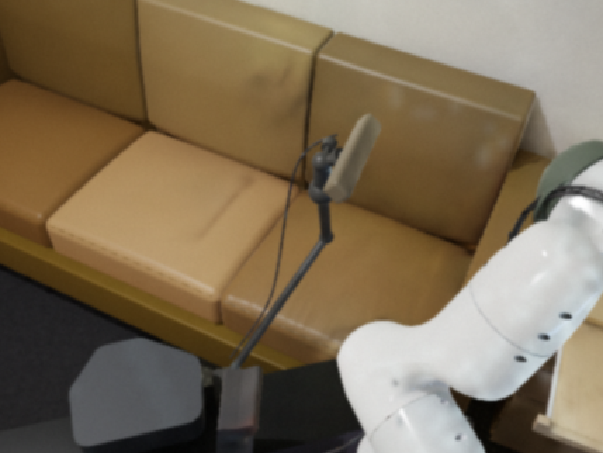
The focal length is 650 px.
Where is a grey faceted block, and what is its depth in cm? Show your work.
Position in the image: (160, 411)
Endpoints: (70, 410), (203, 380)
Size in the image = √((203 - 70)² + (410 - 380)²) = 136 px
Actual size ≈ 21.3 cm
Distance from the camera = focal length × actual size / size in the image = 650 × 21.3 / 136 = 101.8 cm
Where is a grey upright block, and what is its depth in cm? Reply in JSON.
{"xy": [242, 419], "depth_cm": 87.5}
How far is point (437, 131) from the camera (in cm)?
172.0
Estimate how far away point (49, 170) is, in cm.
197.3
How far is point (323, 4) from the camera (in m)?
1.812
